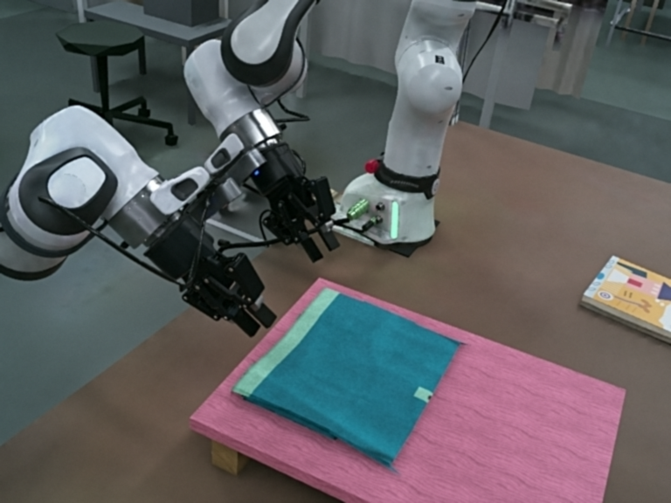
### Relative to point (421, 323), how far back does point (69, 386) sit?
Point (69, 386) sits 926 mm further back.

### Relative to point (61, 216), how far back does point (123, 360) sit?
Point (123, 360) sits 357 mm further back.

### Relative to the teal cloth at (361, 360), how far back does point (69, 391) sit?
Point (69, 391) sits 1005 mm further back.

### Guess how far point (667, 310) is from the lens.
Roughly 1320 mm.

